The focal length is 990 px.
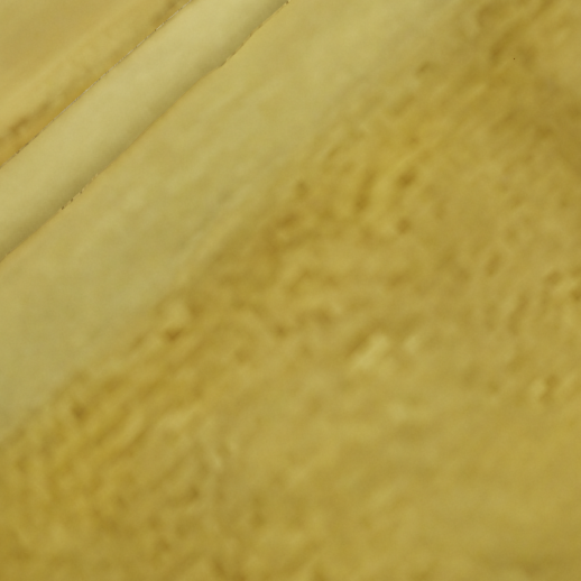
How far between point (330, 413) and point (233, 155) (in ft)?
0.085

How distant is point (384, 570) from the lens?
9.0cm

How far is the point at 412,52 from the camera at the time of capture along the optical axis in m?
0.094

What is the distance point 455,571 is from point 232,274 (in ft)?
0.114

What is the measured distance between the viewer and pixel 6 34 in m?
0.104

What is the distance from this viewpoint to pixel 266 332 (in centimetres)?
9.7

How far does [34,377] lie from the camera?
0.096 meters

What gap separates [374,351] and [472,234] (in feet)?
0.050

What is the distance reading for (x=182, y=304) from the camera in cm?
9.5

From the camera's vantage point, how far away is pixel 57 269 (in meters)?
0.093

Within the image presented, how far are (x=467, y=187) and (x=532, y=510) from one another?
32mm

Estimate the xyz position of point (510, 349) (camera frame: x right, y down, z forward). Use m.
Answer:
(0.022, 0.006, 0.097)

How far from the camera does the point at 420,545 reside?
9.1 cm

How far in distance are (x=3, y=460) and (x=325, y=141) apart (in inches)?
1.70

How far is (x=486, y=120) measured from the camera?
96 millimetres

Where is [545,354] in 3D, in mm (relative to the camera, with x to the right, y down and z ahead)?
(25, 6, 97)

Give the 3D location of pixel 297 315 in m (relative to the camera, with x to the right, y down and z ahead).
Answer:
(0.001, 0.002, 0.097)

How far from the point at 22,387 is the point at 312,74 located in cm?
4.0
